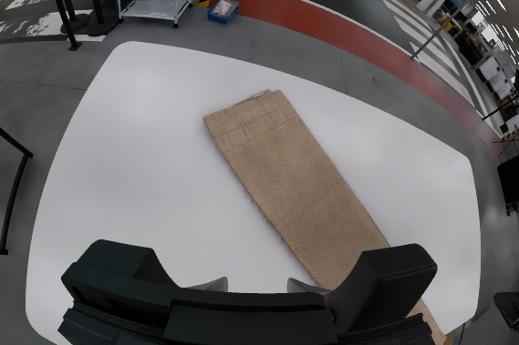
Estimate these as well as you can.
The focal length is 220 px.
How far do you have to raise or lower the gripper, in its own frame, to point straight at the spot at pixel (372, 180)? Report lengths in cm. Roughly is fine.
down by 4

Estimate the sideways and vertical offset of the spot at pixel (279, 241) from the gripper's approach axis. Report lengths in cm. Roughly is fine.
right by 3 / down by 9

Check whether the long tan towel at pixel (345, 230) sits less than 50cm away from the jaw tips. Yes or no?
yes

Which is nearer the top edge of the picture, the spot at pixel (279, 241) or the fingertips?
the spot at pixel (279, 241)

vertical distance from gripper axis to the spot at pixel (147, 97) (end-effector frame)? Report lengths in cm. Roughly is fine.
up by 12

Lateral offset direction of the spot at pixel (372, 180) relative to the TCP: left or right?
right

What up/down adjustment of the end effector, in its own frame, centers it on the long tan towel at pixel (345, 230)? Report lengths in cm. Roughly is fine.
down by 10

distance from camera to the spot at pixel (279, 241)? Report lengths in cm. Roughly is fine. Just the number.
32

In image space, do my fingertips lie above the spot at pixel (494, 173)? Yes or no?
no

